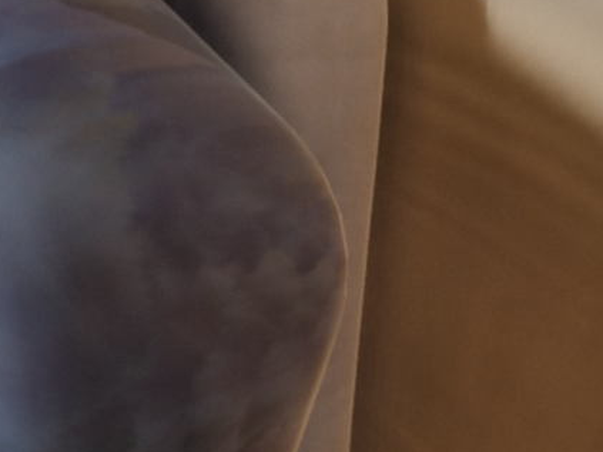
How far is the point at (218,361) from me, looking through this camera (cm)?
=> 9.5 cm
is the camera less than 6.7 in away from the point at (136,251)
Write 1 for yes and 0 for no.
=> 1
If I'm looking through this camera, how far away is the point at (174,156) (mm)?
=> 95 mm
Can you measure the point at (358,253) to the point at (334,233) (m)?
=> 0.071 m
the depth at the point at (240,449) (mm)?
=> 107 mm
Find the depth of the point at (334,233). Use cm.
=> 10.8 cm
